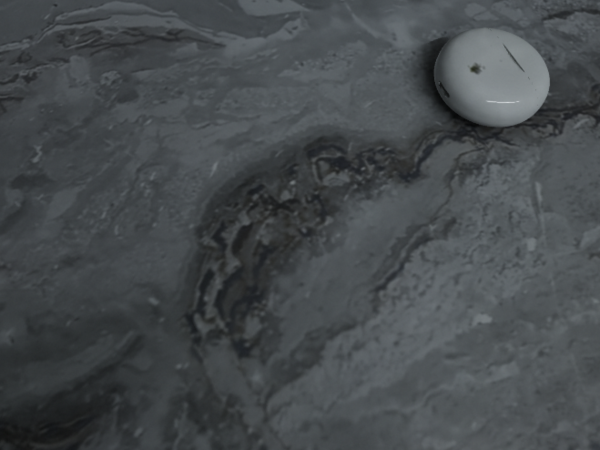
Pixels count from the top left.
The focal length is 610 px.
What's the as-the-crow-flies distance from the spot at (x=244, y=34) to the spot at (x=15, y=362) (cm)? A rough figure will do.
Answer: 17 cm
what's the real distance the spot at (x=249, y=250) to the spot at (x=265, y=362)
Report lengths in cm. A rough figure will do.
Answer: 4 cm
I'd like the distance from the camera to the spot at (x=146, y=439). Report lengths in cm. A rough figure will do.
Answer: 20 cm
which of the spot at (x=249, y=250) and the spot at (x=244, y=34) does the camera see from farther away
Answer: the spot at (x=244, y=34)
